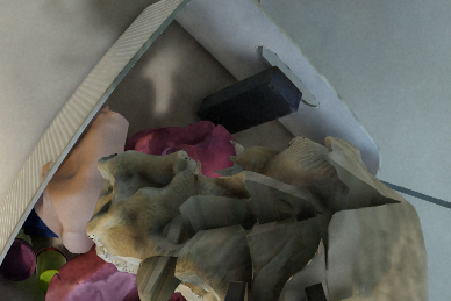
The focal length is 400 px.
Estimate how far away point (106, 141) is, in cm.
29.8
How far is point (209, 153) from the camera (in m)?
0.356
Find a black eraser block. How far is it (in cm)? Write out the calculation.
Position in the image: (273, 102)
Opposite edges: (239, 81), (258, 125)
Size in the image = √((258 - 239)² + (125 - 81)²) = 48 px
True size ≈ 5.5 cm
Depth = focal length × true size / size in the image = 400 × 5.5 / 48 = 45.8 cm
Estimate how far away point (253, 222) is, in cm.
18.8
